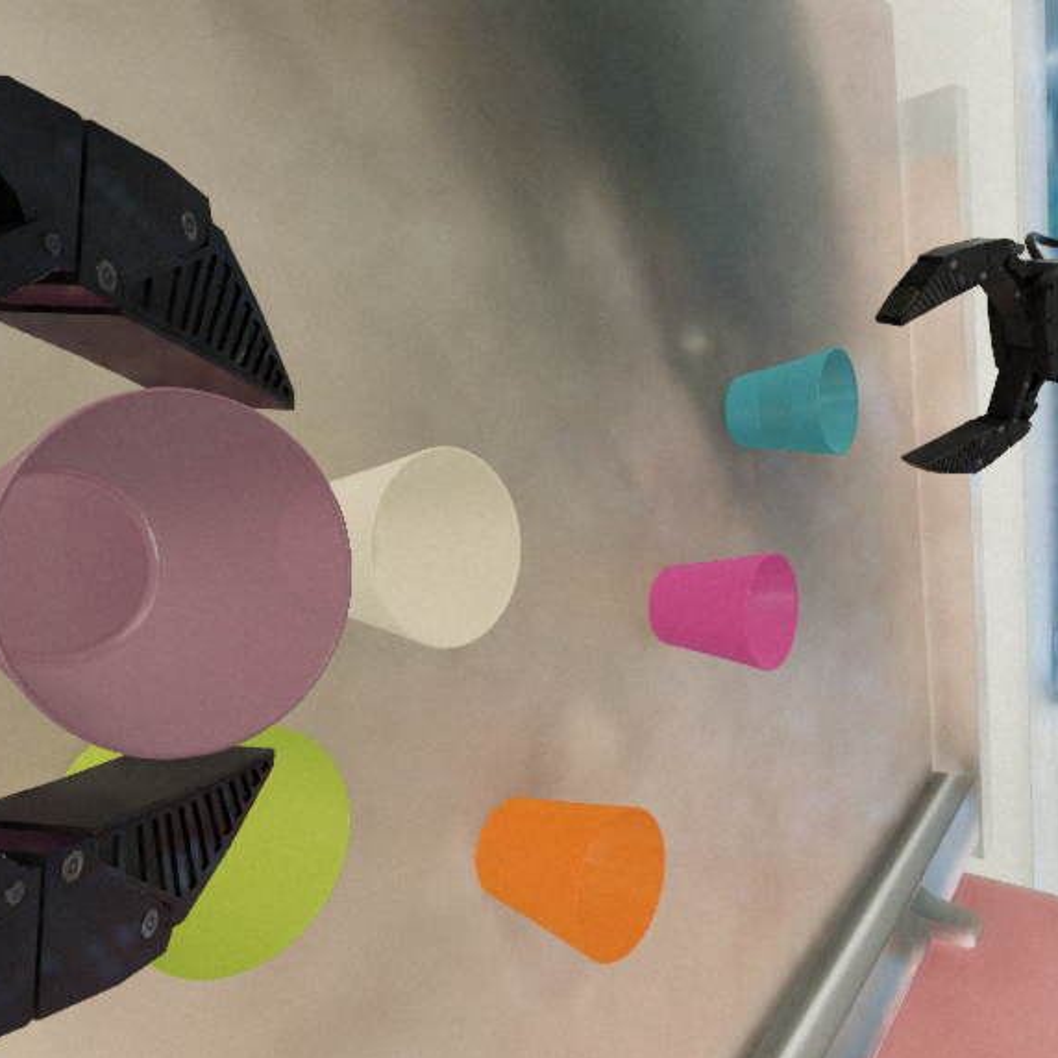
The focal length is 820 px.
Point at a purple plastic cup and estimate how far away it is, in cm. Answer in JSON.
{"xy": [159, 605], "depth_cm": 24.9}
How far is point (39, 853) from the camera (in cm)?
11.7
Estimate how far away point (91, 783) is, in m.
0.154
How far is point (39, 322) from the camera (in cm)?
13.3
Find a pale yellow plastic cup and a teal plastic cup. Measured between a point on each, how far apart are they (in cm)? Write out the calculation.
Pale yellow plastic cup: at (448, 539), depth ≈ 37.6 cm
Teal plastic cup: at (777, 411), depth ≈ 61.7 cm
Difference across the image ≈ 24.1 cm
Depth difference = 61.7 - 37.6 = 24.1 cm
Distance = √(difference across the image² + depth difference²) = √(24.1² + 24.1²) = 34.1 cm
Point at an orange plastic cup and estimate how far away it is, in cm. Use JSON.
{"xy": [570, 879], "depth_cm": 40.1}
